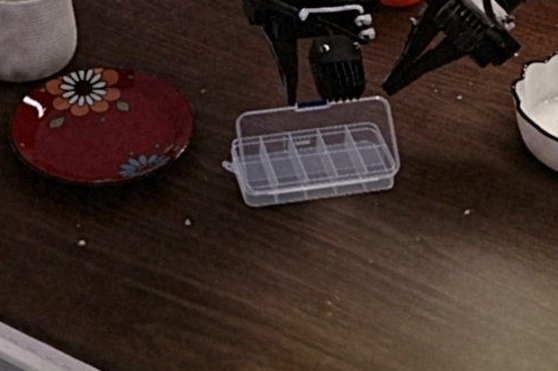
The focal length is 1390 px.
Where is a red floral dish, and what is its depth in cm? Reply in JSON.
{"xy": [57, 141], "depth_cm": 118.4}
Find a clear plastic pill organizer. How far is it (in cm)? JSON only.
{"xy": [306, 152], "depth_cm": 111.9}
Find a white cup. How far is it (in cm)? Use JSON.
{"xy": [11, 44], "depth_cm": 124.2}
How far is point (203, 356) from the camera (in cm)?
99.3
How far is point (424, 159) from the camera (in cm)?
117.3
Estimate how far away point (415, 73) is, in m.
1.13
